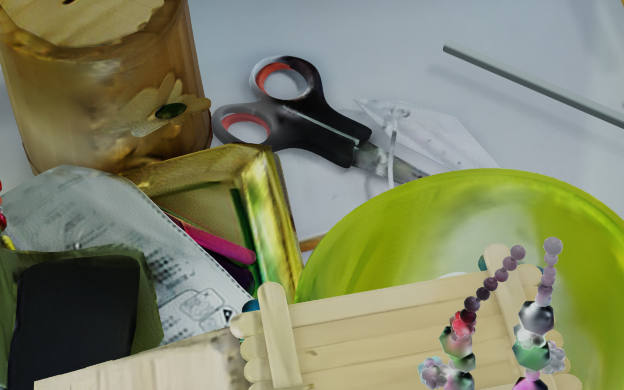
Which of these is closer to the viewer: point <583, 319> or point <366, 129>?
For point <583, 319> versus point <366, 129>, closer to the camera is point <583, 319>.

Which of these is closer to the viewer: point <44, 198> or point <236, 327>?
For point <44, 198> versus point <236, 327>, closer to the camera is point <236, 327>.

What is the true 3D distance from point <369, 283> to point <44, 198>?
As the crow flies, point <369, 283> to point <44, 198> is 170 mm.

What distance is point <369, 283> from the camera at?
The distance between the camera and point <369, 283> comes out to 573 mm.

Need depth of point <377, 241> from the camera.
The z-distance from the camera to point <377, 241> is 560 mm.

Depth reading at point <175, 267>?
Relative to the camera, point <175, 267> sits at a depth of 610 mm.

